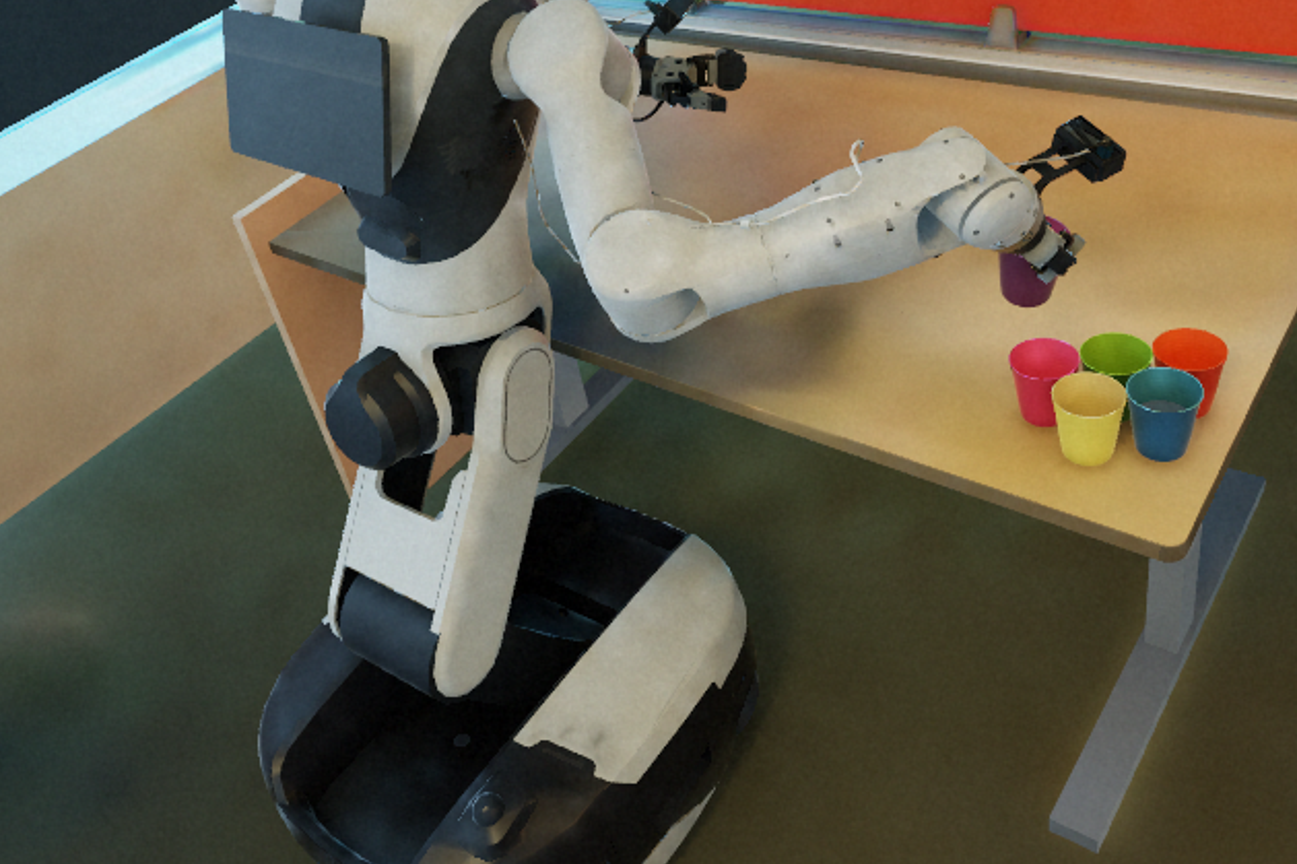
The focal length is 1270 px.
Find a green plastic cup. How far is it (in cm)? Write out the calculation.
Position in the image: (1133, 351)
Edges: (1082, 343), (1145, 369)
Span in the image = sqrt((1145 - 1082)^2 + (369 - 343)^2) = 68 px
Actual span ≈ 7.6 cm
Depth = focal length * actual span / span in the image = 1270 * 7.6 / 68 = 141.9 cm
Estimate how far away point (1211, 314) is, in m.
1.599
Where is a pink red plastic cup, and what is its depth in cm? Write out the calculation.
Position in the image: (1036, 394)
Edges: (1044, 338), (1044, 426)
Span in the image = 426 - 338 = 88 px
Actual span ≈ 10.3 cm
Depth = focal length * actual span / span in the image = 1270 * 10.3 / 88 = 148.6 cm
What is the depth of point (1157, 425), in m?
1.375
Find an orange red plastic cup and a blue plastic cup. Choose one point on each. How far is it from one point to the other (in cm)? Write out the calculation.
Orange red plastic cup: pixel (1170, 351), depth ≈ 147.3 cm
Blue plastic cup: pixel (1172, 407), depth ≈ 142.1 cm
Gap across the image ≈ 6.4 cm
Depth gap = 147.3 - 142.1 = 5.2 cm
Distance = sqrt(gap across the image^2 + depth gap^2) = sqrt(6.4^2 + 5.2^2) = 8.2 cm
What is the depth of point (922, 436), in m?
1.526
